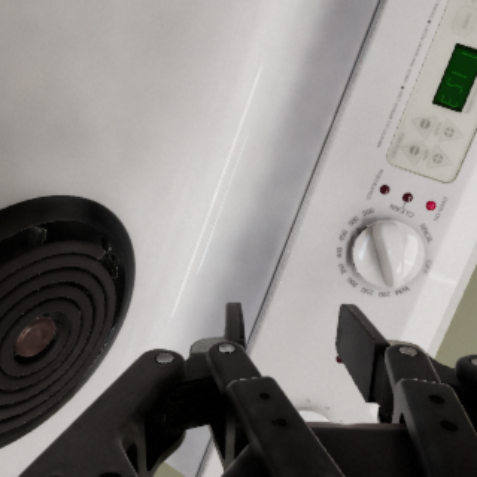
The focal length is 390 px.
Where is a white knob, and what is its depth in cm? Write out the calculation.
Pixel: (389, 252)
Opposite edges: (351, 254), (424, 254)
Span in pixels = 424 - 351 = 73 px
Real span ≈ 5.1 cm
Distance = focal length × real span / span in pixels = 390 × 5.1 / 73 = 27.2 cm
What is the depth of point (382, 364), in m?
0.123
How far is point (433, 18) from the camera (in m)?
0.280
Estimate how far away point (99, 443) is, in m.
0.079
